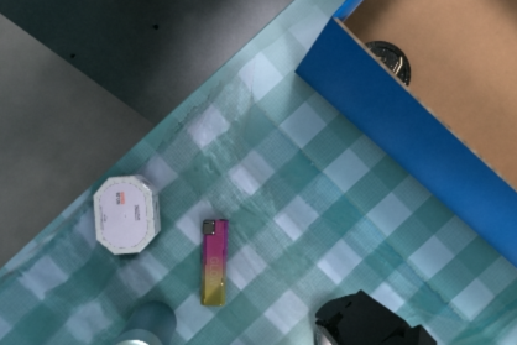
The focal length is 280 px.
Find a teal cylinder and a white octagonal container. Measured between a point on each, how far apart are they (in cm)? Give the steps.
Teal cylinder: at (160, 314), depth ≈ 24.9 cm
White octagonal container: at (119, 200), depth ≈ 24.6 cm
Difference across the image ≈ 10.6 cm
Depth difference = 24.9 - 24.6 = 0.3 cm
Distance = √(difference across the image² + depth difference²) = √(10.6² + 0.3²) = 10.6 cm
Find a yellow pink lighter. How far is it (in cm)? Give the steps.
Location: (209, 265)
Opposite edges: (213, 306), (216, 219)
Size in the image = √((216 - 213)² + (306 - 219)²) = 87 px
Real size ≈ 8.2 cm
Distance = focal length · real size / size in the image = 280 · 8.2 / 87 = 26.4 cm
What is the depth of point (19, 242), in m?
0.919
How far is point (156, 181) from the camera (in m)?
0.271
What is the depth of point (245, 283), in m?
0.275
